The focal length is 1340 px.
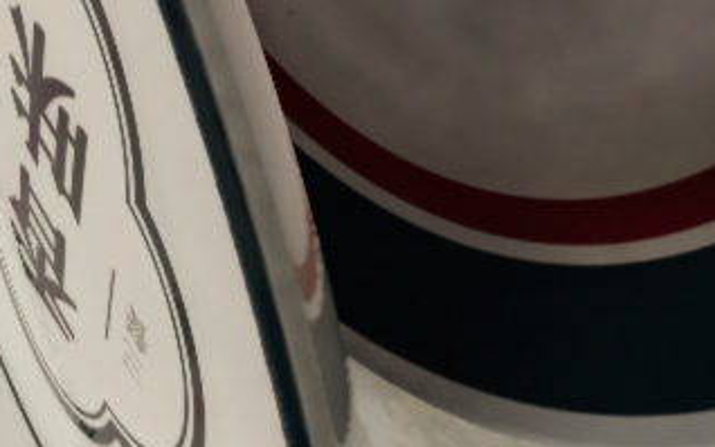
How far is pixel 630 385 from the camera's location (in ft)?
0.448

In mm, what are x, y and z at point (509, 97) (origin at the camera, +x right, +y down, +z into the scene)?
(17, -14, 150)

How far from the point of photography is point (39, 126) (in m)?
0.148

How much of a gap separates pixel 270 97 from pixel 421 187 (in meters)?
0.085

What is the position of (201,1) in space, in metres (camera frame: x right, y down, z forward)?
(-0.008, -0.012, 0.072)

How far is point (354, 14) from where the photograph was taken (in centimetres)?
16.7

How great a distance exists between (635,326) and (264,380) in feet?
0.143

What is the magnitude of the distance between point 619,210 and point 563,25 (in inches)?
0.79

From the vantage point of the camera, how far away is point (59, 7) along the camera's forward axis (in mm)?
131

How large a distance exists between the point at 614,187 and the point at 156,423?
0.055 m

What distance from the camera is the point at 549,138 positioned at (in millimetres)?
147

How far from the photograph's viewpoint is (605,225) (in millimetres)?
142

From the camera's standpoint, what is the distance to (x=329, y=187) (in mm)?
176

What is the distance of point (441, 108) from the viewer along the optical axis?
16.0 cm

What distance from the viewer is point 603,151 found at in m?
0.141

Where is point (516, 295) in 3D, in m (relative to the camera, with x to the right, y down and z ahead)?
(0.018, 0.008, 0.153)

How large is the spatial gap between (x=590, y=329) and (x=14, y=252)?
77 millimetres
